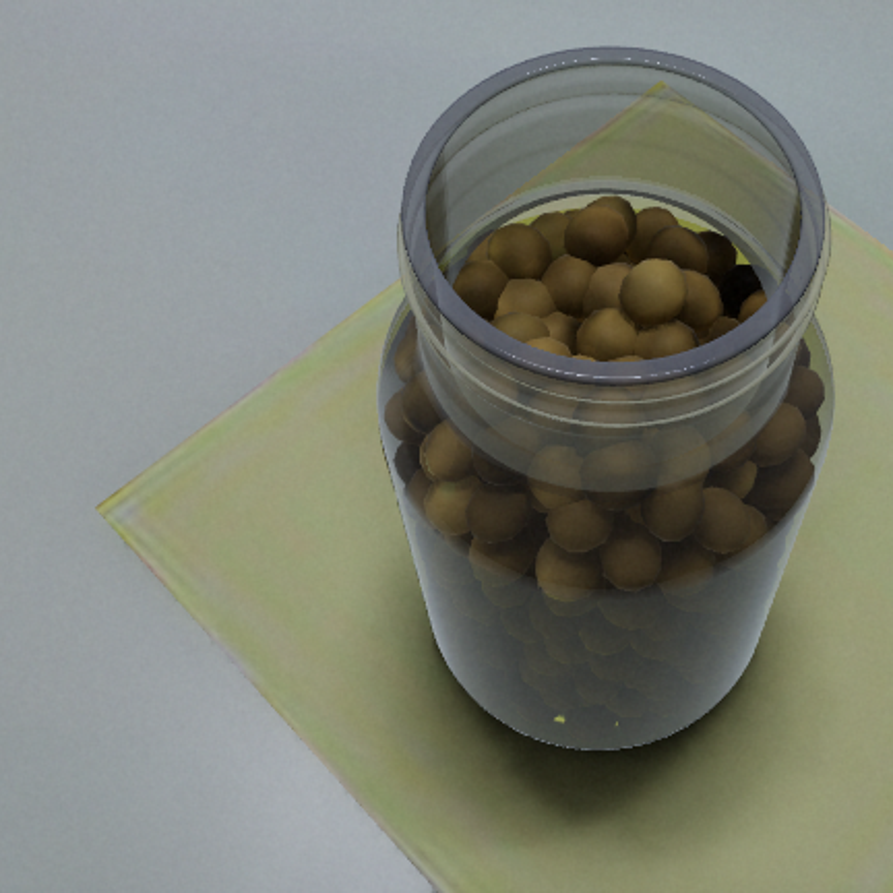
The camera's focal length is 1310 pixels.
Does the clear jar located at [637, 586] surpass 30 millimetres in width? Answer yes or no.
yes
